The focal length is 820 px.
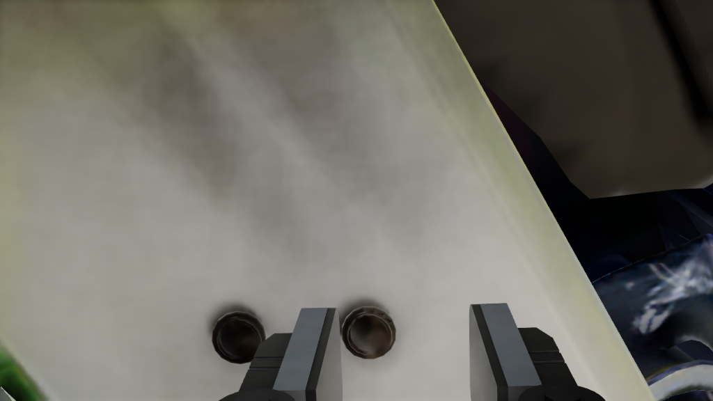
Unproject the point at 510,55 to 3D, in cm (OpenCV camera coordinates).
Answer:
(6.2, -5.8, 32.9)

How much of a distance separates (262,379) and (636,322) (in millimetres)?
646

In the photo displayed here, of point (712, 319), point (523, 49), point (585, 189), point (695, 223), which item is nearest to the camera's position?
point (523, 49)

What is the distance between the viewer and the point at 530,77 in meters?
0.332

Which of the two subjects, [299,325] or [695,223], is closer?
[299,325]

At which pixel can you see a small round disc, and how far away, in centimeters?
(370, 332), 21.0 centimeters

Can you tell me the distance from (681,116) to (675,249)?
0.414 meters

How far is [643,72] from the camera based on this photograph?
31.0 centimetres

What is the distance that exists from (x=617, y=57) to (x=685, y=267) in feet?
1.438

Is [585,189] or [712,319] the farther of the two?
[712,319]

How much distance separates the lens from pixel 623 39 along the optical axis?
30.6cm

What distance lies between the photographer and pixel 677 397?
0.680 meters

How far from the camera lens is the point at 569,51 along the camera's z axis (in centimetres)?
31.6

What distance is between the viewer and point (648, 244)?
97.8 centimetres

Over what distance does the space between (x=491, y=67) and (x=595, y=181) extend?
0.066 meters

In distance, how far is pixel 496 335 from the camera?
0.457ft

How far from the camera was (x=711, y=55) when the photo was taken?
28.2cm

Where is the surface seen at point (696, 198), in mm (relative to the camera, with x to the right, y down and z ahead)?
(320, -2, 775)
